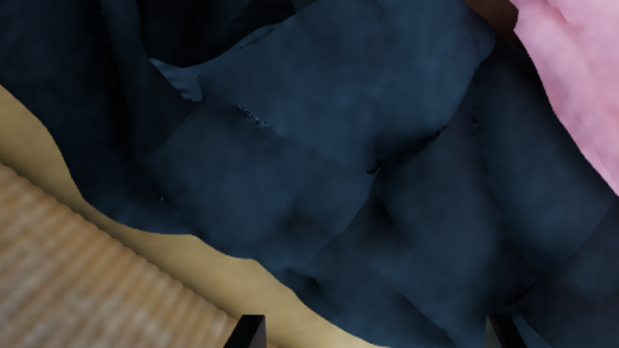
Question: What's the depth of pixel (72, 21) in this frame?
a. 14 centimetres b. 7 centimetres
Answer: a

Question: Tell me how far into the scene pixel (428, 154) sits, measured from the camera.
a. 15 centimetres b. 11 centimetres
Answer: a

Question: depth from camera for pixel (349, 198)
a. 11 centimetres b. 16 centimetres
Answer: b

